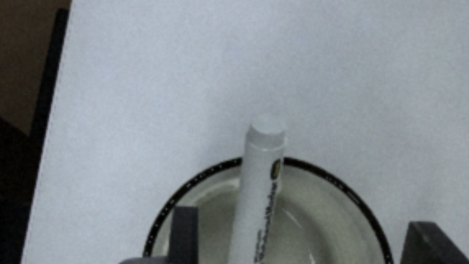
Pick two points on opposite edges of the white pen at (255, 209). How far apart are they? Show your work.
True span ≈ 1.4 cm
Endpoints: (236, 206), (273, 213)
Span in pixels = √((273 − 236)² + (213 − 206)²) = 38 px
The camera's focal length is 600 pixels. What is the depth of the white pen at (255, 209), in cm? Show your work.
Depth = focal length × true span ÷ span in pixels = 600 × 1.4 ÷ 38 = 22.1 cm
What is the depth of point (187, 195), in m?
0.232
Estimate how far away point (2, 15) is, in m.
1.077
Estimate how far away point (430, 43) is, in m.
0.322
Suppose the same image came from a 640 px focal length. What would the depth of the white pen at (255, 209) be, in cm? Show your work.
Depth = focal length × true span ÷ span in pixels = 640 × 1.4 ÷ 38 = 23.6 cm
